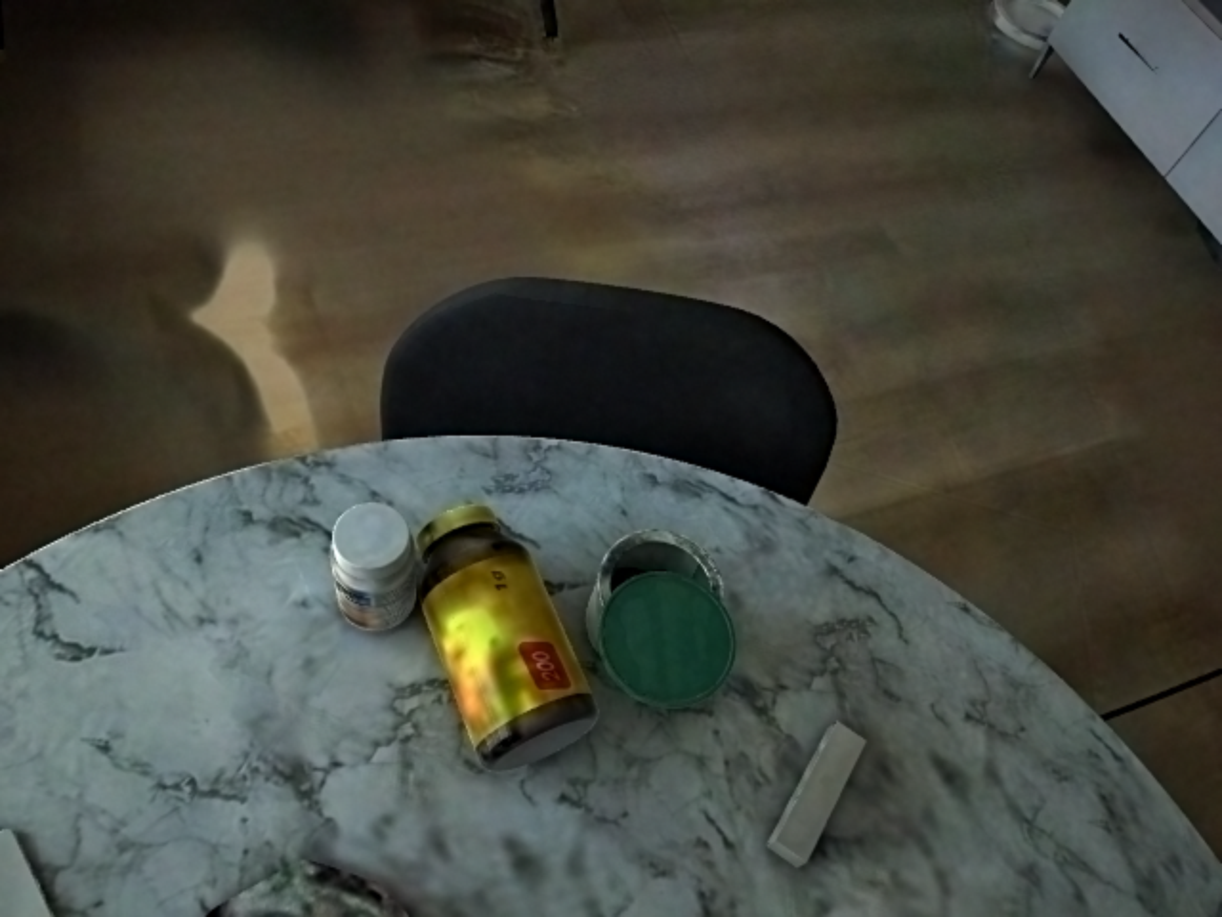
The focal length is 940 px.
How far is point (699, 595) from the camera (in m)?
0.613
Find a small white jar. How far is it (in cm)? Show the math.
Location: (363, 598)
Endpoints: (336, 590), (416, 580)
Size in the image = sqrt((416 - 336)^2 + (590 - 580)^2) = 81 px
Actual size ≈ 4.9 cm
Distance from the camera = focal length * actual size / size in the image = 940 * 4.9 / 81 = 56.9 cm
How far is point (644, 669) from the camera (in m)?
0.580
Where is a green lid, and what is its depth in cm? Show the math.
Location: (680, 623)
Endpoints: (598, 639), (735, 639)
Size in the image = 735 - 598 = 137 px
Actual size ≈ 8.9 cm
Distance from the camera = focal length * actual size / size in the image = 940 * 8.9 / 137 = 61.1 cm
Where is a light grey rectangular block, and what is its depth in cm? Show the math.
Location: (829, 774)
Endpoints: (784, 857), (849, 728)
Size in the image = sqrt((849 - 784)^2 + (857 - 728)^2) = 144 px
Actual size ≈ 9.7 cm
Distance from the camera = focal length * actual size / size in the image = 940 * 9.7 / 144 = 63.3 cm
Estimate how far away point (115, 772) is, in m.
0.560
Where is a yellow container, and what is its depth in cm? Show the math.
Location: (522, 648)
Endpoints: (456, 529), (547, 756)
Size in the image = sqrt((547 - 456)^2 + (756 - 529)^2) = 245 px
Actual size ≈ 15.4 cm
Distance from the camera = focal length * actual size / size in the image = 940 * 15.4 / 245 = 59.1 cm
